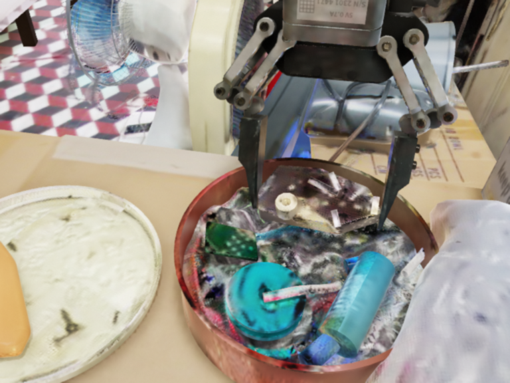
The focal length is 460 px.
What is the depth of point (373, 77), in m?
0.25
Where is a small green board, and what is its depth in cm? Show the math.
Position in the image: (237, 247)
Opposite edges: (205, 236), (256, 245)
Span in the image = sqrt((256 - 205)^2 + (245 - 236)^2) = 52 px
True span ≈ 3.1 cm
Distance = focal length * true span / span in the image = 460 * 3.1 / 52 = 27.4 cm
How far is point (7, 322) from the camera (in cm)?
25.8
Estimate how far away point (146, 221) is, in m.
0.32
